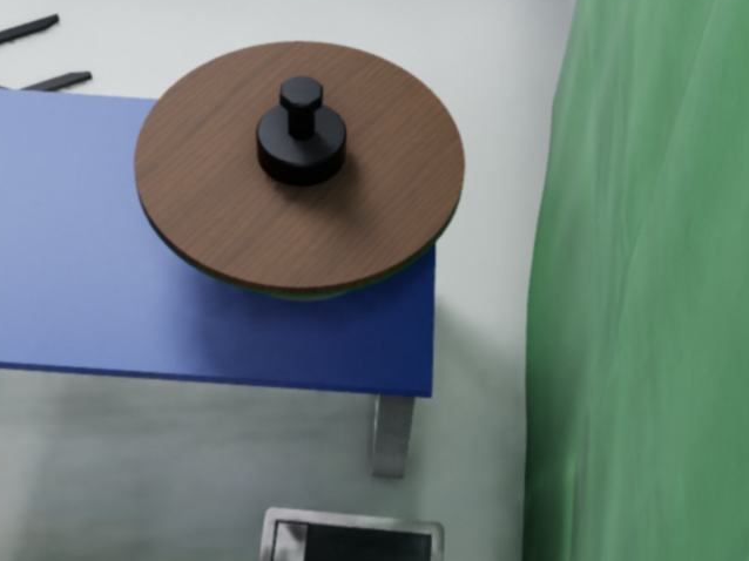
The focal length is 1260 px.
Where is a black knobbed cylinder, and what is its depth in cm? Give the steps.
Pixel: (303, 130)
Endpoints: (301, 76), (301, 186)
Size in the image = 186 - 76 = 110 px
Physical size ≈ 5.1 cm
Depth = focal length · physical size / size in the image = 1260 · 5.1 / 110 = 58.4 cm
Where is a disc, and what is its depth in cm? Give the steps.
Pixel: (191, 161)
Endpoints: (134, 169), (464, 169)
Size in the image = 464 - 134 = 330 px
Physical size ≈ 15.5 cm
Depth = focal length · physical size / size in the image = 1260 · 15.5 / 330 = 59.2 cm
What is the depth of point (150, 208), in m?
0.57
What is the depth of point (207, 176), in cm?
58.5
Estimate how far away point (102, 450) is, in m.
0.69
